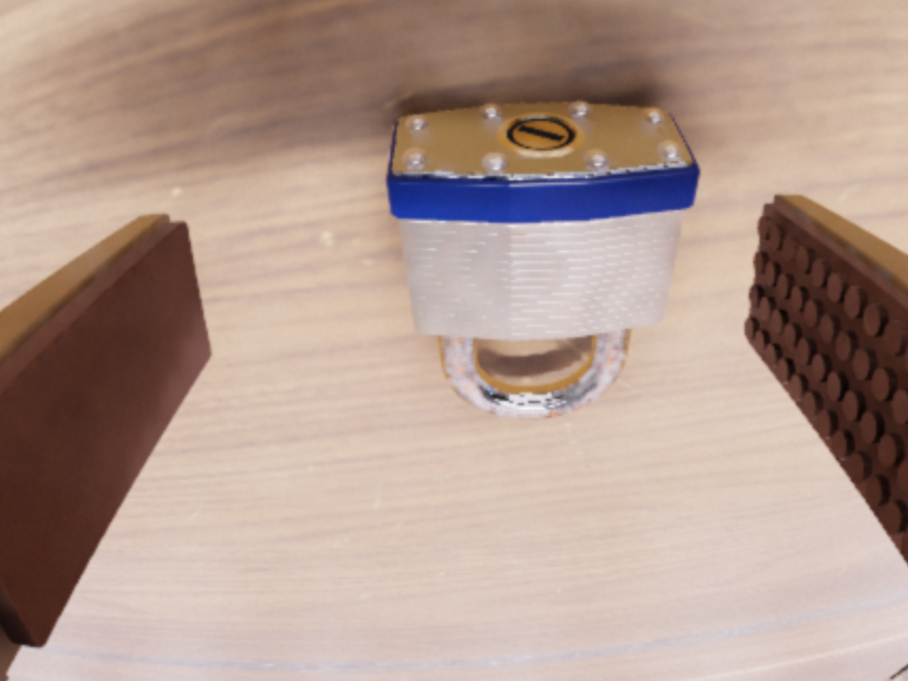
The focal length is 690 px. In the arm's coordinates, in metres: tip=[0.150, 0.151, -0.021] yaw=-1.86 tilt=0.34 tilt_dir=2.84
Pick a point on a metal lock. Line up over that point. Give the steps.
Metal lock: at (527, 234)
Where the gripper would land: (471, 205)
Gap right in the image ≈ 0.009 m
Gap up in the image ≈ -0.006 m
Image right, in the arm's axes = (cos(yaw), sin(yaw)) = (cos(-1.86), sin(-1.86)) = (-0.285, -0.958)
Image up, in the arm's axes = (-sin(yaw), cos(yaw)) = (0.958, -0.285)
Move = gap right × image right + gap up × image up = 0.009 × (-0.285, -0.958) + (-0.006) × (0.958, -0.285) = (-0.008, -0.007) m
Goal = tip + move = (0.150, 0.151) + (-0.008, -0.007) = (0.142, 0.144) m
Length of the move = √((-0.008)² + (-0.007)²) = 0.011 m
Already lined up (within 0.02 m)? 0.011 < 0.02, so yes
